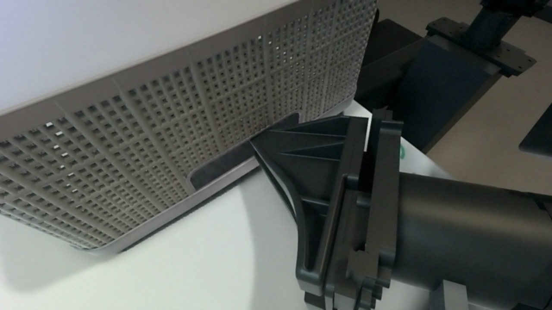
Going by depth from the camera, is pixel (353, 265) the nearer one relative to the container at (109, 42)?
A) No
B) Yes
B) Yes
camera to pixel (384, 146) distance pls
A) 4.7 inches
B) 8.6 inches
A) 4.7 inches
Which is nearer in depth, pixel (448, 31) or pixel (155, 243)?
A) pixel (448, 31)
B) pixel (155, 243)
B) pixel (155, 243)
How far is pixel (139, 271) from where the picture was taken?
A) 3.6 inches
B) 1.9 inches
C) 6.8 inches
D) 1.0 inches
C) 6.8 inches
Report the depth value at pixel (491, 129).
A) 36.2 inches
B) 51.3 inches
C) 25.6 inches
B) 51.3 inches
